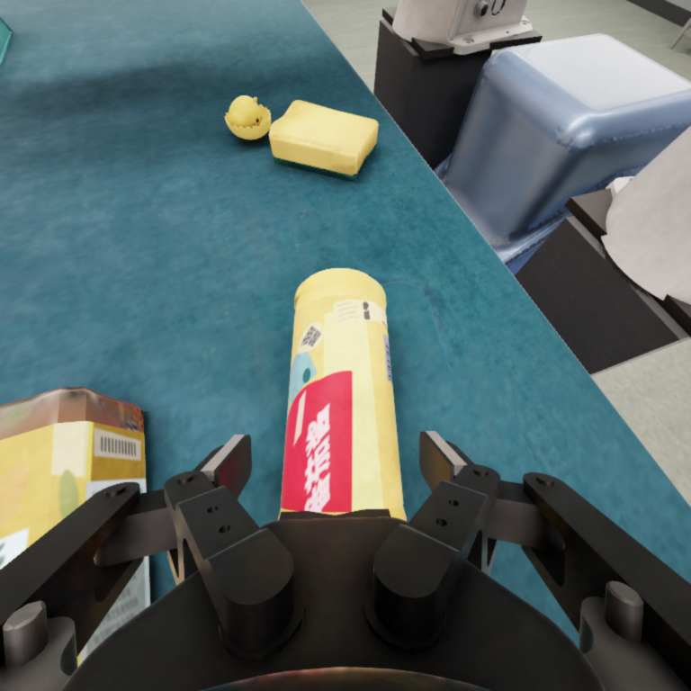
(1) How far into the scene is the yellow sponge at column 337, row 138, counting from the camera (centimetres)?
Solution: approximately 26.8 centimetres
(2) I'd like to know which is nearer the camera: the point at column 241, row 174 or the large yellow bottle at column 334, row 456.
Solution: the large yellow bottle at column 334, row 456
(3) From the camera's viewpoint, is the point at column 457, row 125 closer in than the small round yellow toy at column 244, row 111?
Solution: no
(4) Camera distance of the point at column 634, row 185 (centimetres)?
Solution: approximately 24.3 centimetres
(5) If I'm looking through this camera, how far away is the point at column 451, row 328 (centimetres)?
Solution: approximately 21.0 centimetres
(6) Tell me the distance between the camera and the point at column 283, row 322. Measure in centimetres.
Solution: approximately 20.9 centimetres
